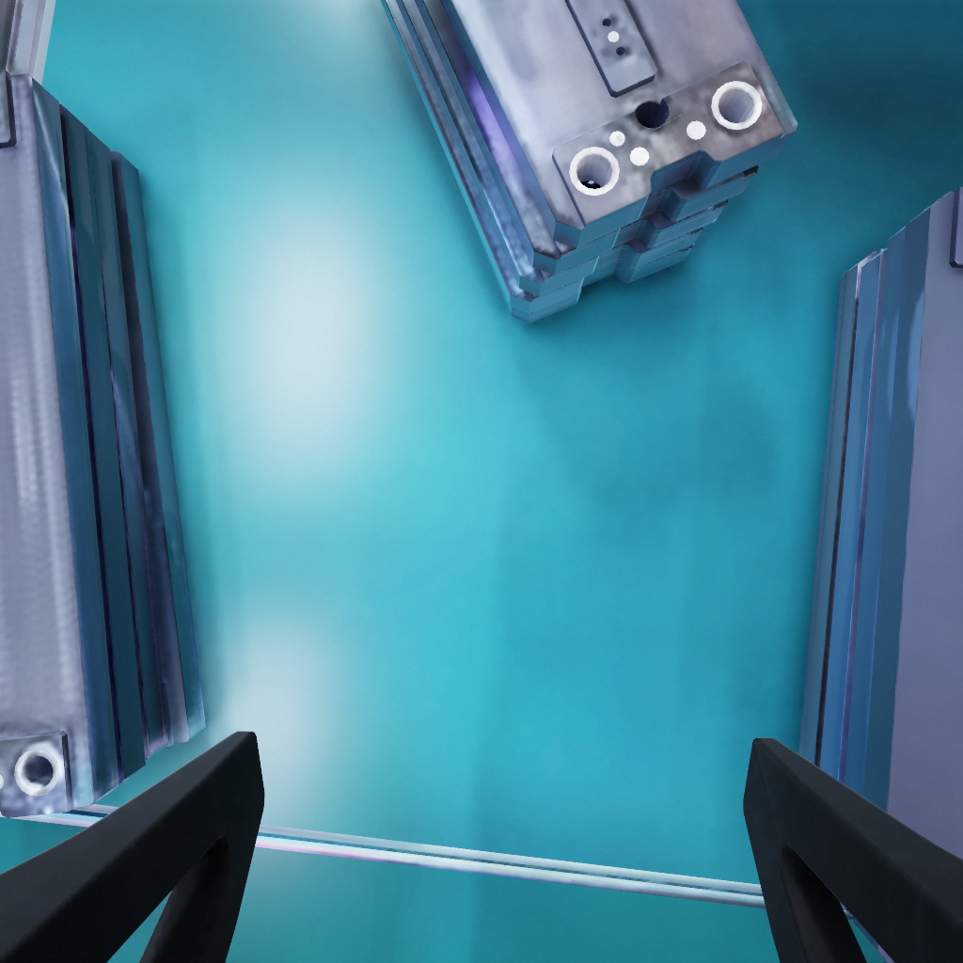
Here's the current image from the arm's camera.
Reaching point (x=313, y=429) means the fingers travel 5.5 cm left, 1.7 cm up and 11.6 cm forward.
Measured sideways from the fingers, the position of point (x=954, y=306) is 9.7 cm right.
Lining up the fingers on point (x=7, y=414) means moving them 11.2 cm left and 3.5 cm up.
Along where the gripper points, the separation between its tips and point (x=7, y=414) is 7.0 cm.
The gripper's vertical error to point (x=954, y=306), expressed in its own frame, is 5.8 cm up.
